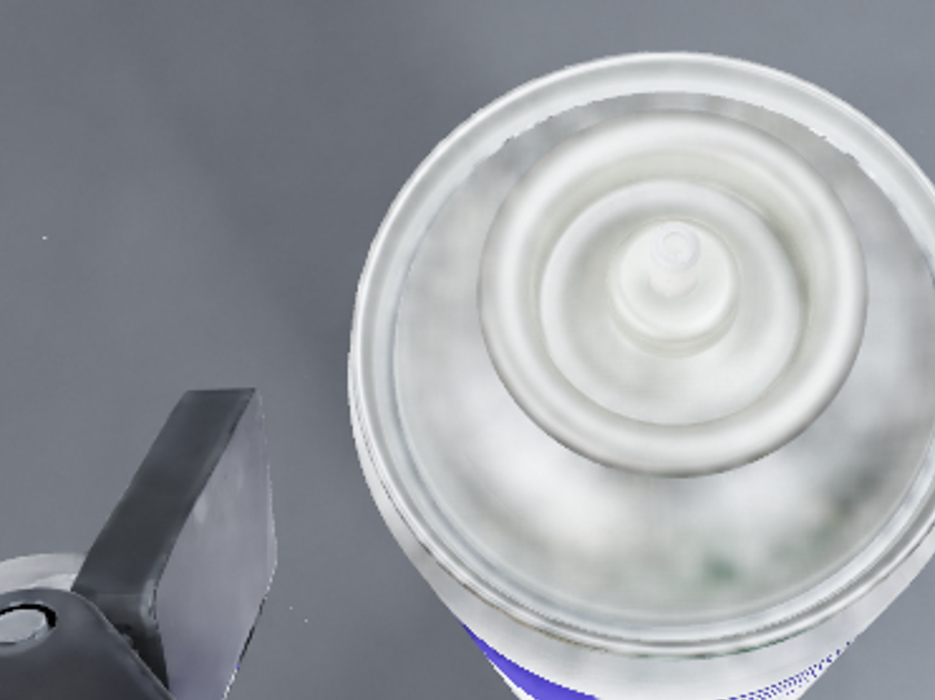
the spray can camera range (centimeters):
13.0
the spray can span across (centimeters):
5.9
